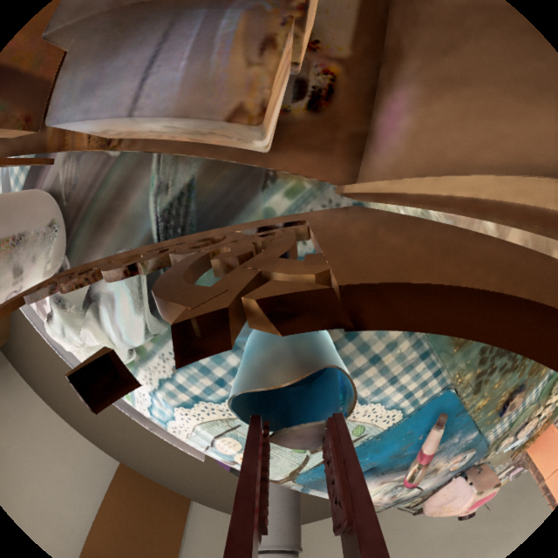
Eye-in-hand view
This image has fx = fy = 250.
Order the pink rotary drill handpiece @ <436, 436> and the small greyish-pink shard @ <305, 432> by distance to the camera: which is closest?

The small greyish-pink shard

Depth to the spot at pixel <255, 180>, please. Don't use digits.

One hundred twenty-three millimetres

how far is the spot at pixel <440, 348> from the small greyish-pink shard @ <305, 432> in real life
Don't use digits.

One hundred thirty-three millimetres

The spot at pixel <277, 500> or the spot at pixel <440, 348>: which one is farther away from the camera?

The spot at pixel <277, 500>

